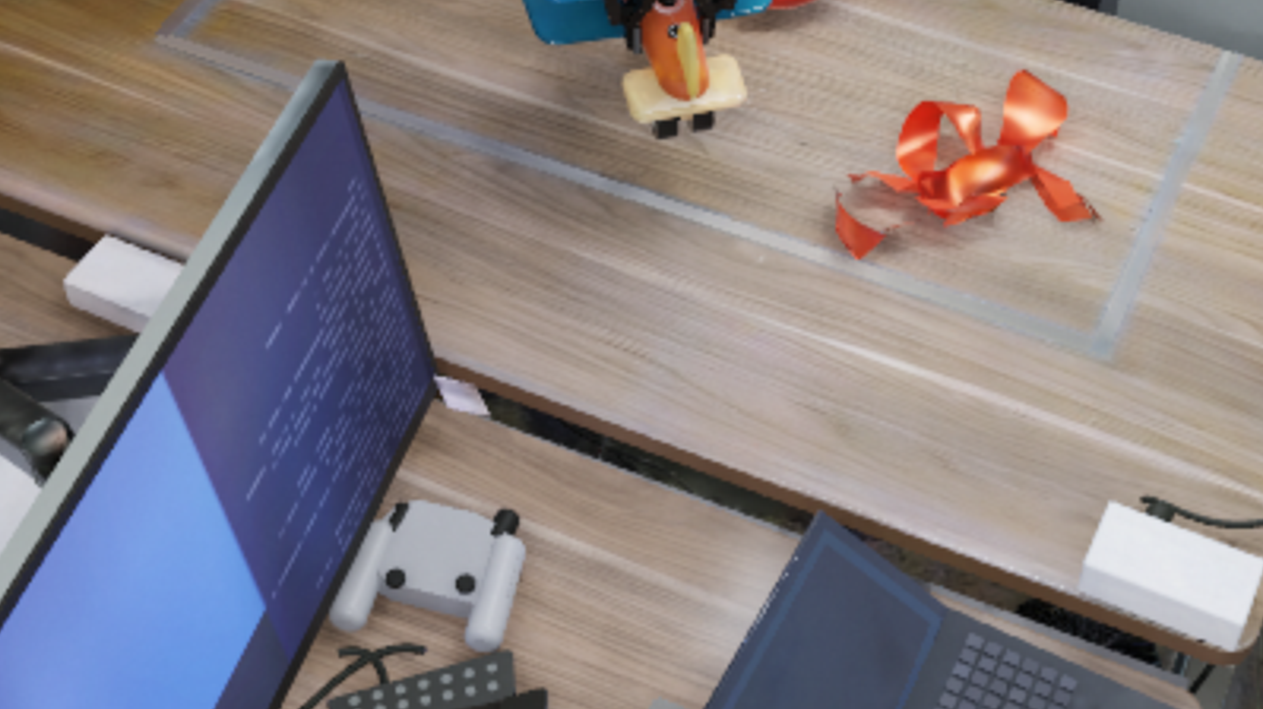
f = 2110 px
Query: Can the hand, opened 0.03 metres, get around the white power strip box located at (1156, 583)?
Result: No.
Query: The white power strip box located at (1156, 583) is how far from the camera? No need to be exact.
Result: The camera is 1.8 metres from the white power strip box located at (1156, 583).
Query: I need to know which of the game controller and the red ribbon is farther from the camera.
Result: The red ribbon is further.
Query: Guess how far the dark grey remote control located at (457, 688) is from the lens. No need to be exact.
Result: The camera is 1.7 metres from the dark grey remote control located at (457, 688).
